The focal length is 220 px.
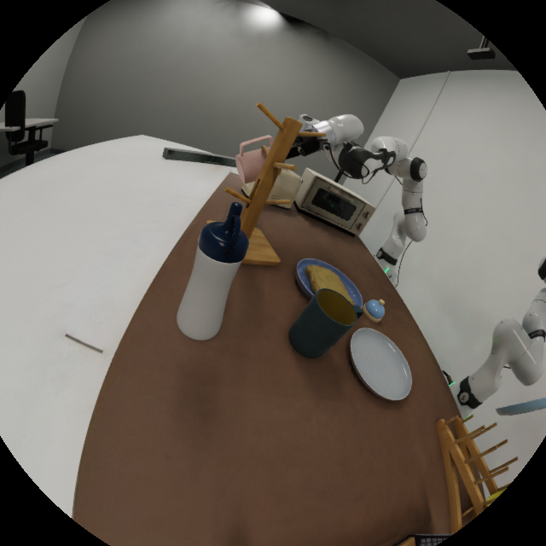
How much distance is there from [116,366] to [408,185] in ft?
3.808

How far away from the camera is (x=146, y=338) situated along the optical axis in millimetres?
257

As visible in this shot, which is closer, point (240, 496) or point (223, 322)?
point (240, 496)

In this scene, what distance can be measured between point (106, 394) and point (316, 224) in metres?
0.957

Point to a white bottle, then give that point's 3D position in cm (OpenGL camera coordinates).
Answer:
(202, 309), at (-8.7, -4.5, -26.0)

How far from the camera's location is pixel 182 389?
0.228 metres

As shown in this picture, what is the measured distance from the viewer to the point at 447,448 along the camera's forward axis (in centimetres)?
24.6

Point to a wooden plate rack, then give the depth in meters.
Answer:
[442,426], 0.293 meters

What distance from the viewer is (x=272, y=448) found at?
8.29 inches

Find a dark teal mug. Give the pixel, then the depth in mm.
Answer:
[304, 336], 336 mm

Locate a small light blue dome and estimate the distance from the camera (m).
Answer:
(376, 309), 0.527 m

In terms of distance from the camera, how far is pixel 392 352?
1.482ft

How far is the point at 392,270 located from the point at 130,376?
121.2 cm

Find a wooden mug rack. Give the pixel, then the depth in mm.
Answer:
(260,254), 524 mm

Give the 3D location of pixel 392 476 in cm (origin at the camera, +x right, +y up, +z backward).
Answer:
(19.2, -32.7, -20.4)

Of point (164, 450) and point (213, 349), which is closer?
point (164, 450)

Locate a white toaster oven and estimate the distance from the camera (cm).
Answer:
(330,200), 96.0 cm

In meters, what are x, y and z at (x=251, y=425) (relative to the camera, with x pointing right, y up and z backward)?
(-0.027, -0.191, -0.227)

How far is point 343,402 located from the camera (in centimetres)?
30.5

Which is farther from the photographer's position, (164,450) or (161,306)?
(161,306)

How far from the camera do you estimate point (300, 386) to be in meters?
0.303

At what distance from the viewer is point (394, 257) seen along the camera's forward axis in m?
1.033

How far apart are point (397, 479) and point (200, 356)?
1.250 ft
